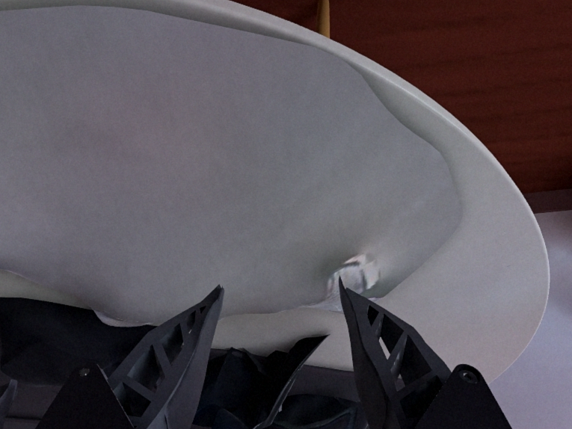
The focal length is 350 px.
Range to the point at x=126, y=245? 0.248 m
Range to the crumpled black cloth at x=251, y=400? 0.396 m
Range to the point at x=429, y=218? 0.247 m
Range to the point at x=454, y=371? 0.098 m
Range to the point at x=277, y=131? 0.194 m
